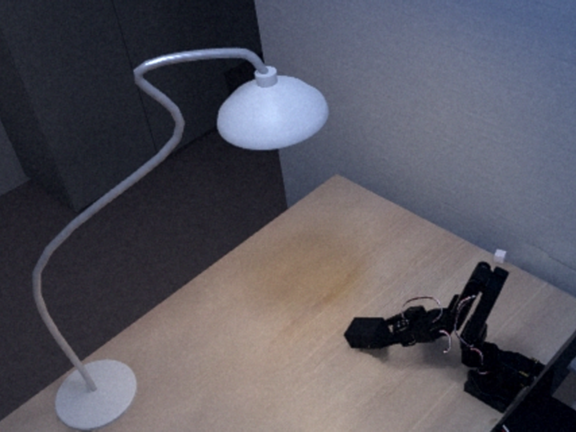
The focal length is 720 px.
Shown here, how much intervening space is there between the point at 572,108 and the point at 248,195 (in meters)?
1.88

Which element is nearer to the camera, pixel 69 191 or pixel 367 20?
pixel 367 20

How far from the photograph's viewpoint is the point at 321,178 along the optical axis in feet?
6.61

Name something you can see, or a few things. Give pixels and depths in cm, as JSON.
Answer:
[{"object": "black box", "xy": [371, 330], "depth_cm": 135.8}]

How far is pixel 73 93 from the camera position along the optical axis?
9.151 feet

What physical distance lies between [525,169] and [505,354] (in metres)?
0.39

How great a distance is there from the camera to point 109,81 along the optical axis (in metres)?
2.89

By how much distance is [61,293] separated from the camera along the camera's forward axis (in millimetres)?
2720

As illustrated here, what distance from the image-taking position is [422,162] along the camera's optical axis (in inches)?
65.23

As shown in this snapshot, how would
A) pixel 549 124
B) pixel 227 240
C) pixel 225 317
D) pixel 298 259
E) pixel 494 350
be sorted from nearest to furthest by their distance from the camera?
pixel 494 350 < pixel 549 124 < pixel 225 317 < pixel 298 259 < pixel 227 240

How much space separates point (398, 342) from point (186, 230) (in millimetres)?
1715

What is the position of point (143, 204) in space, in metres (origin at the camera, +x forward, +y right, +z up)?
(3.081, -0.621, 0.049)

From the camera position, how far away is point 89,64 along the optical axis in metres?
2.79

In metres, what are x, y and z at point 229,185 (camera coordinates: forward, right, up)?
(3.107, -0.251, 0.131)

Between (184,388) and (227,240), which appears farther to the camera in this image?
(227,240)

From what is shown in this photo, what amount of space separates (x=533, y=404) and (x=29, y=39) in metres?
2.12

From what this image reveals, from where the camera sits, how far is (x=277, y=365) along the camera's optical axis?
1.40 m

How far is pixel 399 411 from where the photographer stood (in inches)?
50.63
